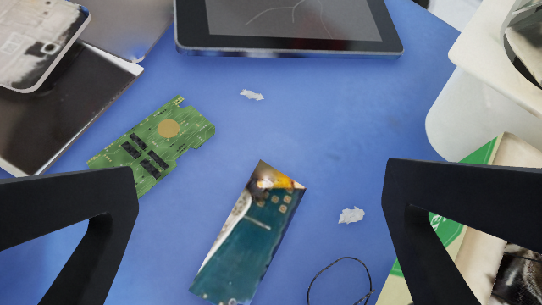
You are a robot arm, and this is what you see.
the teal circuit board at (258, 230) depth value ... 20.9 cm
depth reading for the spot at pixel (129, 157) ... 21.3 cm
estimated 3D distance, the teal circuit board at (258, 230) to the green circuit board at (169, 135) ... 9.0 cm
the green circuit board at (169, 135) depth ... 22.4 cm
farthest of the spot at pixel (414, 183) and the spot at pixel (461, 228) ... the spot at pixel (461, 228)
the spot at pixel (522, 284) depth ... 16.3 cm
